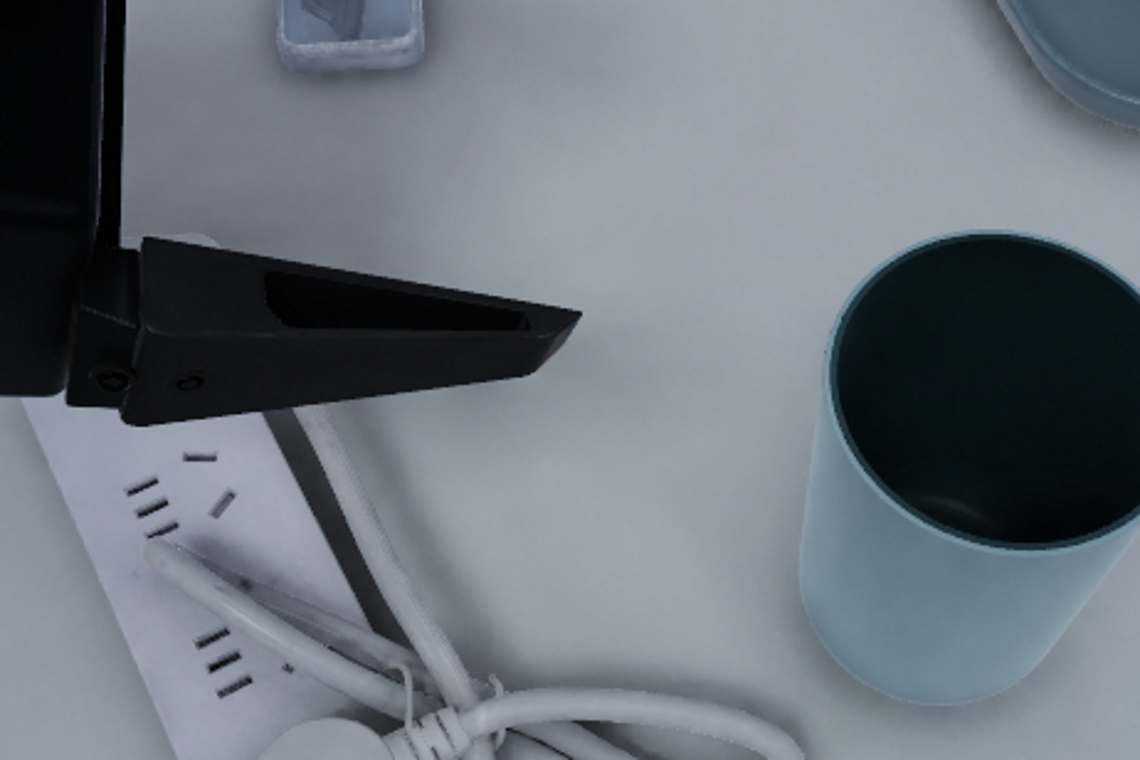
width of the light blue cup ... 2.7 inches
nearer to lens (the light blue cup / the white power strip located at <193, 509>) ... The light blue cup
